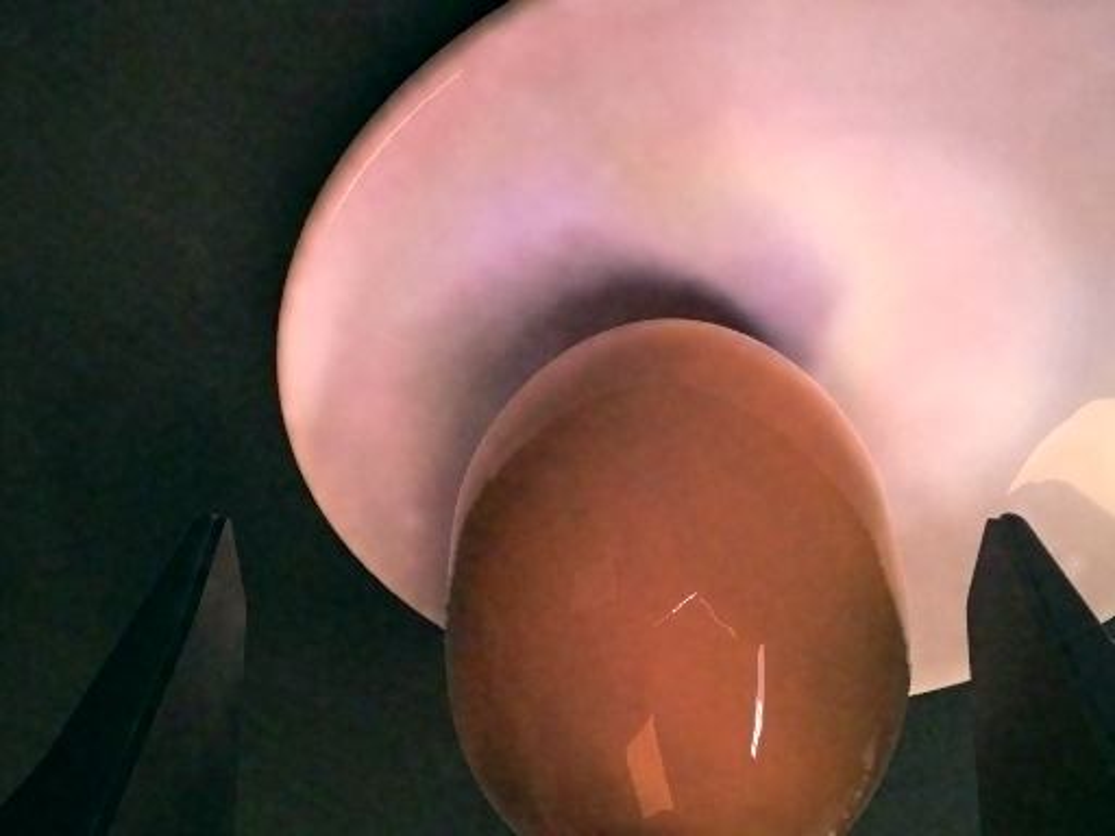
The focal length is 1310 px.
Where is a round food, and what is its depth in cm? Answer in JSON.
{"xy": [730, 578], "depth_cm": 10.0}
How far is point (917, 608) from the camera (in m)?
0.152
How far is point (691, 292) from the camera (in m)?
0.126
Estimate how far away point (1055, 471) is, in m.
0.140
